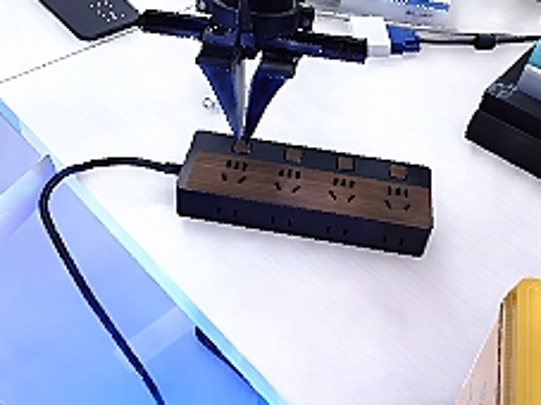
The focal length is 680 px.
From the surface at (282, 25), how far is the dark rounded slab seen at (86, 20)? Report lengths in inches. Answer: Somewhere around 12.4 inches.
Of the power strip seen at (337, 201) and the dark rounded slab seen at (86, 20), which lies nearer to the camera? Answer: The power strip sits closer.
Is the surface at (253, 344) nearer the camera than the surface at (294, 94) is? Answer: Yes
